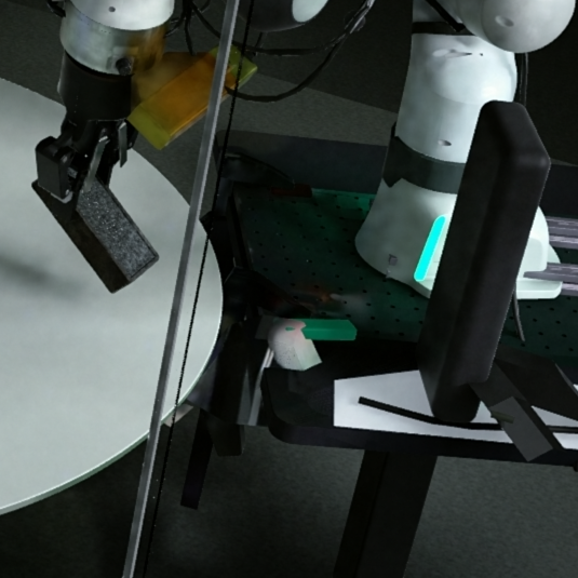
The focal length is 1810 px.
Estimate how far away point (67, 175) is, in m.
1.56
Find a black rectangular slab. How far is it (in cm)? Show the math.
Position in the image: (471, 268)
Edges: (439, 418), (523, 105)
Span in the image = sqrt((523 - 439)^2 + (418 - 105)^2) = 324 px
True span: about 30.2 cm
Depth = focal length * true span / span in the image = 1810 * 30.2 / 324 = 168.7 cm
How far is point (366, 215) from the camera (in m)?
2.01
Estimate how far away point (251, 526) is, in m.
3.16
